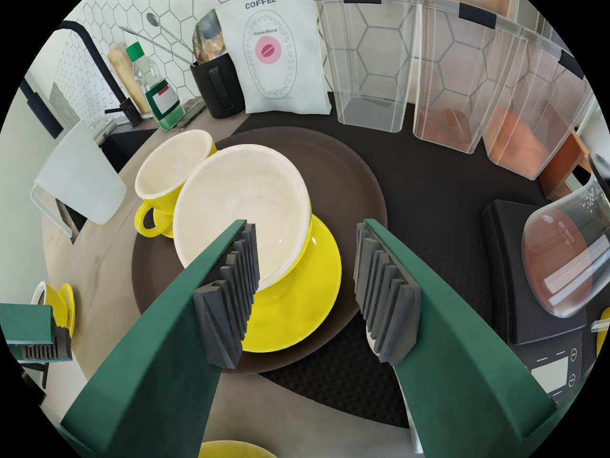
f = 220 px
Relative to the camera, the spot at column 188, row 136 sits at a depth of 20.8 centimeters.
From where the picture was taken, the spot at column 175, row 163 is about 22.5 centimeters away.
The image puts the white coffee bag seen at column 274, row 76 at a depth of 26.1 centimeters.
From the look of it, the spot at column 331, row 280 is 15.3 centimeters from the camera.
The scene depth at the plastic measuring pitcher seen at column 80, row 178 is 19.8 centimeters.
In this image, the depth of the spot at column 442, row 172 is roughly 21.0 centimeters.
